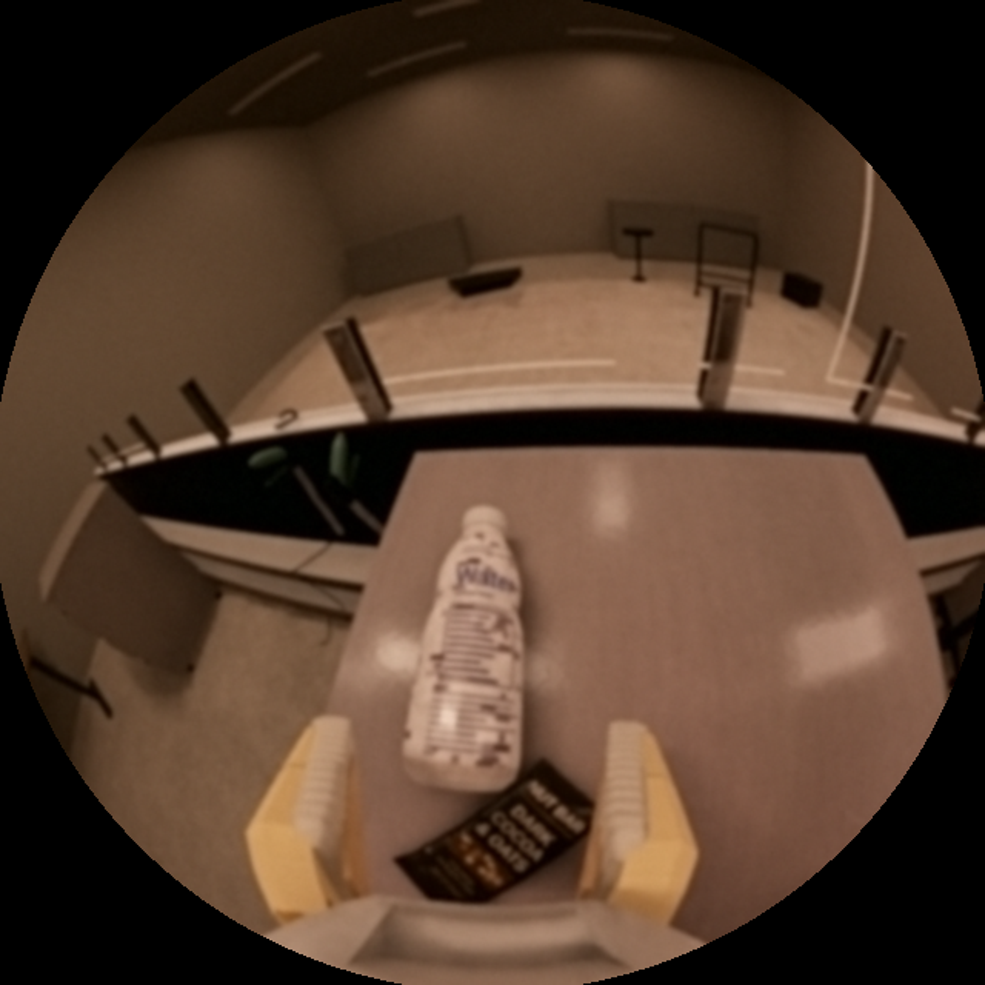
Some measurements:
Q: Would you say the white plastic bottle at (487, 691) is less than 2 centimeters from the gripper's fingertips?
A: No
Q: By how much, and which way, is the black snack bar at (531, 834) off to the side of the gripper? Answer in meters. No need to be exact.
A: Right by 0.03 meters
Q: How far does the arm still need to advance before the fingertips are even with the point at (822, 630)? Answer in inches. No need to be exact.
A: Roughly 2 inches
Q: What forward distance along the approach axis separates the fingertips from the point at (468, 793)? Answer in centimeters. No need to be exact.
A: Roughly 5 centimeters
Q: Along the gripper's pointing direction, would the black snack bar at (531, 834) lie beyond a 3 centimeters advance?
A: No
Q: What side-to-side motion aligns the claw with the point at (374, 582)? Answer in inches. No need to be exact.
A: Left by 4 inches
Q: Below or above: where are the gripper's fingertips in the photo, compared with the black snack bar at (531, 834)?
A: Above
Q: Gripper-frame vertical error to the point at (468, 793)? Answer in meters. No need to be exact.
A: Down by 0.09 meters
